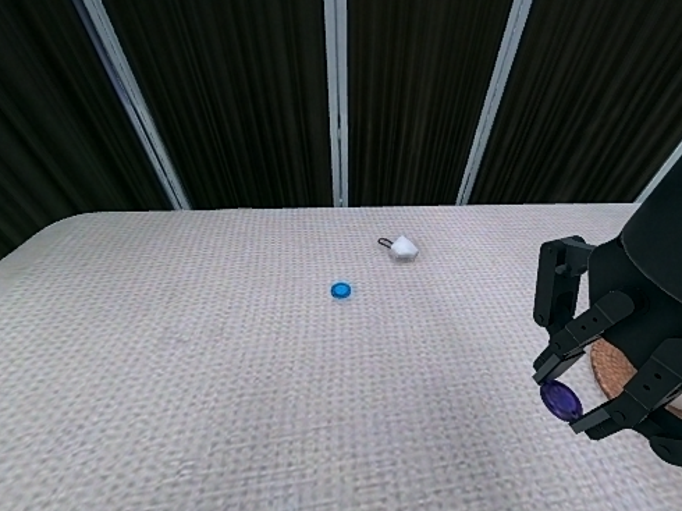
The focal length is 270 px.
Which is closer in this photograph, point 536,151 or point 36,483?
point 36,483

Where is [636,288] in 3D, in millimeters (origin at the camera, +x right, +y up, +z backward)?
(140, -16, -103)

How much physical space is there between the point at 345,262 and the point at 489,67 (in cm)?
88.4

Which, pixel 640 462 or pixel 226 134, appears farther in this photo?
pixel 226 134

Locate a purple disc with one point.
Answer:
[562,407]

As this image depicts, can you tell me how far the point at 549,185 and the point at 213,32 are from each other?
109.9 cm

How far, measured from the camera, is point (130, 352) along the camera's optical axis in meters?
0.345

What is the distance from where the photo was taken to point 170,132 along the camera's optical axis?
0.909m

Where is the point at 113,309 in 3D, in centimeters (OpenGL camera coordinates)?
(-27.6, -7.2, -39.6)

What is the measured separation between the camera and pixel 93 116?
78.8 centimetres

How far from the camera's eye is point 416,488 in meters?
0.219

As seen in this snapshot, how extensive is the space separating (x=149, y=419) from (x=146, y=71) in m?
0.880

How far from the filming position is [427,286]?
0.393 m

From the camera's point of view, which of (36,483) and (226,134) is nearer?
(36,483)

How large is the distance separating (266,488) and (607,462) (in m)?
0.313

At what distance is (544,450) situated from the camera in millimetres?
225

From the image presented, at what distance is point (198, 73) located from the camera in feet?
2.641

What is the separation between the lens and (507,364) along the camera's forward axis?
0.291 m
